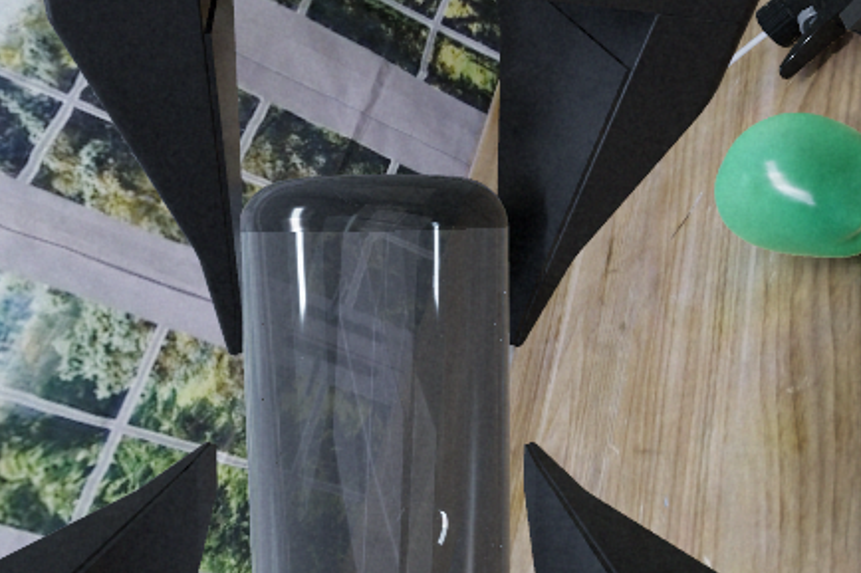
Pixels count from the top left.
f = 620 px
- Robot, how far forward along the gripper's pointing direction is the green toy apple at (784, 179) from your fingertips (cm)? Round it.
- approx. 14 cm
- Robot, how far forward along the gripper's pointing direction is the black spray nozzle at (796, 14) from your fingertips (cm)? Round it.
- approx. 24 cm
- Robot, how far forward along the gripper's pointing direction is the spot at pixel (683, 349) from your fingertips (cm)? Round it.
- approx. 23 cm
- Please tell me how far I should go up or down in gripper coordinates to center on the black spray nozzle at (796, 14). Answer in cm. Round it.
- up 19 cm
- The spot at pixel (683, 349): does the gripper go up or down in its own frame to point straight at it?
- down
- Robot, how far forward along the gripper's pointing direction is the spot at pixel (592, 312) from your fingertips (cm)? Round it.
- approx. 33 cm
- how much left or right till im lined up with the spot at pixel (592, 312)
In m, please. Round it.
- right 0.15 m
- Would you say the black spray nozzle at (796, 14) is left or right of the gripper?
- right
